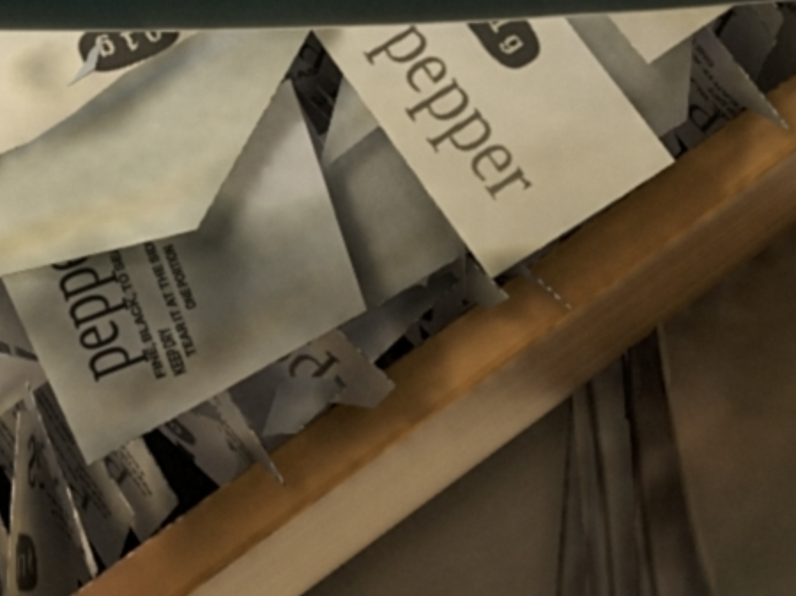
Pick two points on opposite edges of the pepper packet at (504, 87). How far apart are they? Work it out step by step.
True size ≈ 2.8 cm
Edge pixels: (405, 159), (577, 35)
Size in pixels = sqrt((577 - 405)^2 + (159 - 35)^2) = 212 px
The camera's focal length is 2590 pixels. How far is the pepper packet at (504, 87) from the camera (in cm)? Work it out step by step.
Depth = focal length * true size / size in pixels = 2590 * 2.8 / 212 = 34.2 cm
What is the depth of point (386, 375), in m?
0.319
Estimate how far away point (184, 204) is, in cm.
31.7
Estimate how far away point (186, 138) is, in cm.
32.1
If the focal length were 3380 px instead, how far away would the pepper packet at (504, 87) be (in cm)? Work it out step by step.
Depth = focal length * true size / size in pixels = 3380 * 2.8 / 212 = 44.6 cm
